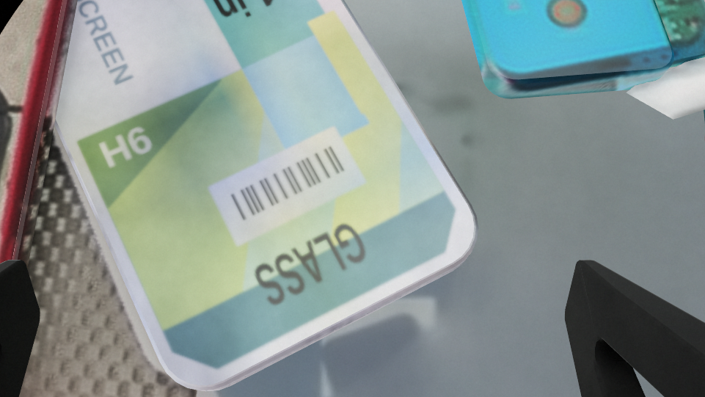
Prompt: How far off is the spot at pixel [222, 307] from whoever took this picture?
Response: 18.1 cm

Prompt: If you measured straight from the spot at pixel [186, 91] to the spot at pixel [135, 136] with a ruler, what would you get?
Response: 2.0 cm

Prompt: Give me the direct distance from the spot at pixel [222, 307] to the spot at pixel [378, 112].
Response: 6.9 cm

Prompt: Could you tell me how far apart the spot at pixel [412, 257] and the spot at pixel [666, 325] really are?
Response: 9.2 cm

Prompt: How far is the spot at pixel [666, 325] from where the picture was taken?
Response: 9.5 cm

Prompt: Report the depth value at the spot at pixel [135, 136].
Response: 19.6 cm

